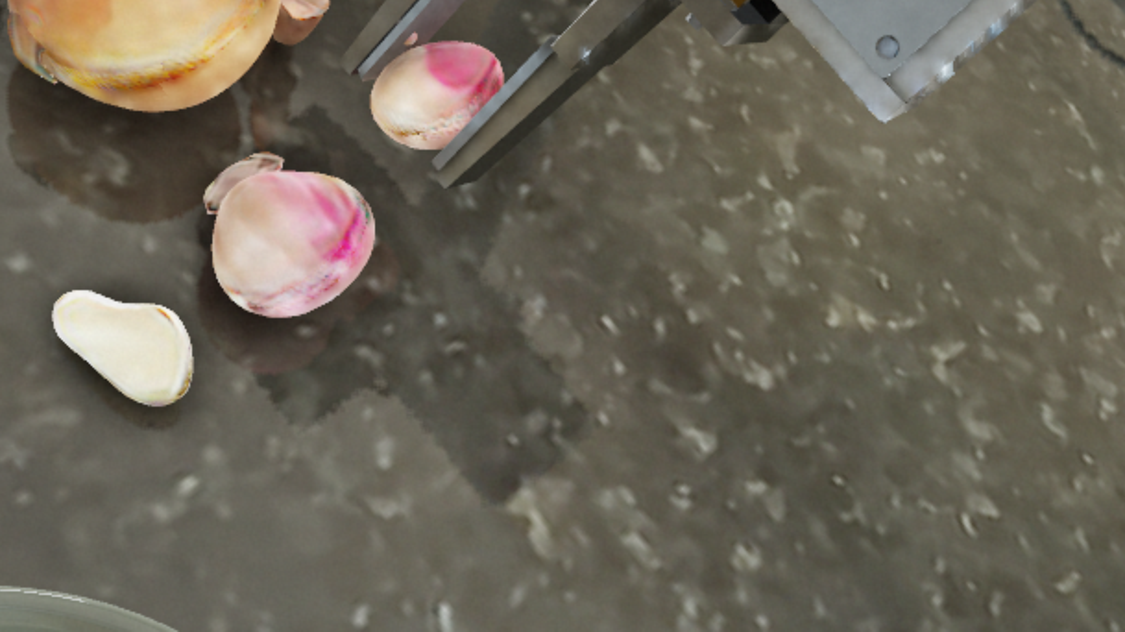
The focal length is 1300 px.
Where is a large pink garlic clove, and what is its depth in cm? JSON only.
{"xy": [320, 220], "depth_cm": 29.0}
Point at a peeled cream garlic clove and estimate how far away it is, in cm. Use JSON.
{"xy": [128, 339], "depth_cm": 27.9}
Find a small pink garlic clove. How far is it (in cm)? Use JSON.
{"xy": [425, 82], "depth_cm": 29.2}
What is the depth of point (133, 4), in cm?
28.1
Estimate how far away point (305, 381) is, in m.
0.307
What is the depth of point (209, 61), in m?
0.293
